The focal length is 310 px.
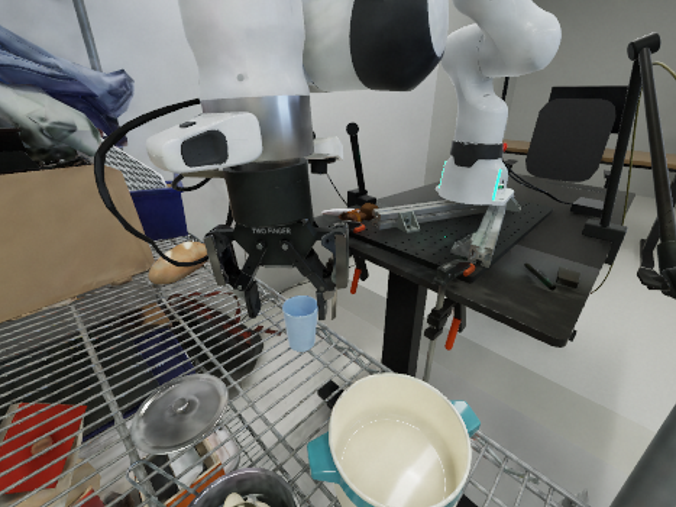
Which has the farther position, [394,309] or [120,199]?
[394,309]

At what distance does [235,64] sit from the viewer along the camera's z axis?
0.207m

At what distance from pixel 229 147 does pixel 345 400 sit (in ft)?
0.852

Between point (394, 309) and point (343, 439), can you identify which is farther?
point (394, 309)

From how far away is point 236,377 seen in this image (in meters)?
1.248

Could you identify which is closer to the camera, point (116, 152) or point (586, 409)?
point (116, 152)

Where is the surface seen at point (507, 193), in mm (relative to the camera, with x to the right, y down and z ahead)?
(449, -162, 791)

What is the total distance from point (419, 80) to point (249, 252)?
22.3 centimetres

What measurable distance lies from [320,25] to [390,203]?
0.750 meters

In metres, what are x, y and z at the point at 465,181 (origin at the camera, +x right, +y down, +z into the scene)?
(0.308, -0.175, 0.723)

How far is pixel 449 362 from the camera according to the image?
1.386m

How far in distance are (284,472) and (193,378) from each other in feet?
2.061

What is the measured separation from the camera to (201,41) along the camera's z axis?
8.04 inches

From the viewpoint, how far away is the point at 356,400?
1.104 feet

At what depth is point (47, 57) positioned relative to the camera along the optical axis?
31.67 inches

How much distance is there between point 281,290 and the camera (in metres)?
1.881

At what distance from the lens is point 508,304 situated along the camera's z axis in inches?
19.32
